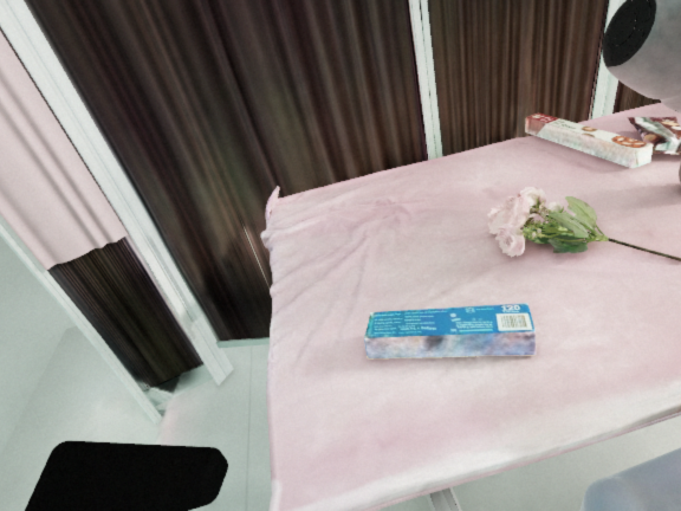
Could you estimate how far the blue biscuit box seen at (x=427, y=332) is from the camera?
51.0 centimetres.
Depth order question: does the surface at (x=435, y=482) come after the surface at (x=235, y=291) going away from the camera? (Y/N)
N.
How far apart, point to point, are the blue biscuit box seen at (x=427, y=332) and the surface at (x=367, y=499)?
19.6 centimetres.
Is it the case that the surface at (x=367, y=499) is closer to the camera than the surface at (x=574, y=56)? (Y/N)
Y.
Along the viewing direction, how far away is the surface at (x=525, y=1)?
92.2 centimetres.
